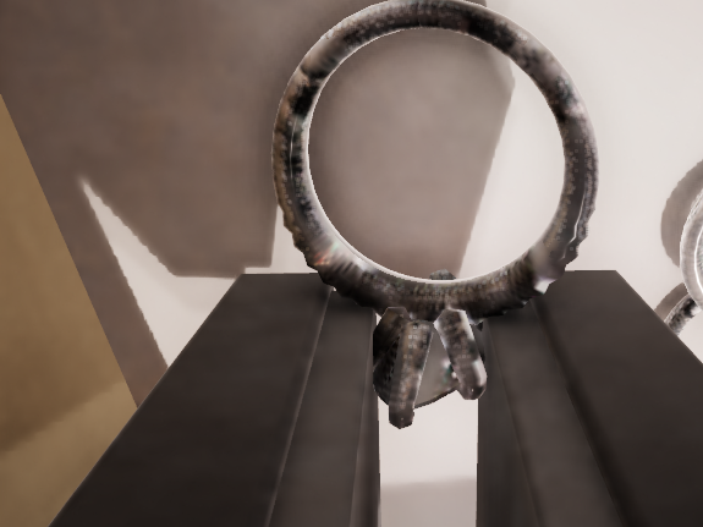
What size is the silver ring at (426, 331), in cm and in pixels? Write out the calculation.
Physical span ≈ 1.9 cm
Edge pixels: (353, 14), (512, 309)
Span in pixels = √((512 - 353)² + (309 - 14)²) = 335 px
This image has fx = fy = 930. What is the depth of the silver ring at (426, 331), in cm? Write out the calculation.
Depth = focal length × physical span / span in pixels = 930 × 1.9 / 335 = 5.3 cm
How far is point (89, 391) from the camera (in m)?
0.068
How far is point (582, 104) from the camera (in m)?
0.050
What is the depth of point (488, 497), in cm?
5.8
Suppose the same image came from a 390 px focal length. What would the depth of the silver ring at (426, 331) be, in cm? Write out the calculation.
Depth = focal length × physical span / span in pixels = 390 × 1.9 / 335 = 2.2 cm
